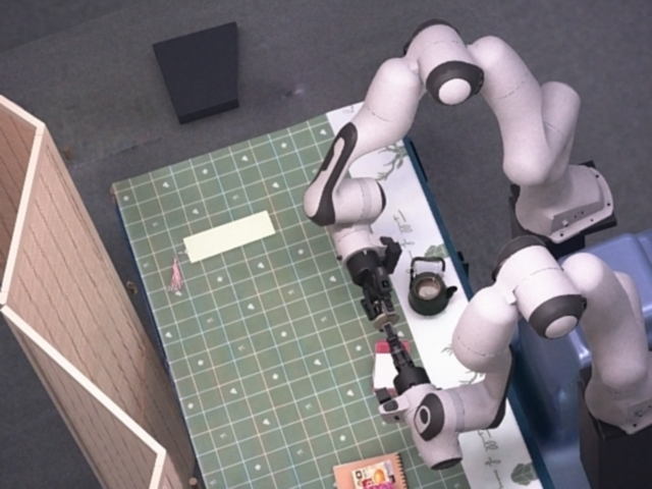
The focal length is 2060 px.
The black block at (x=182, y=60) — how wide is it in reality? About 0.22 metres.
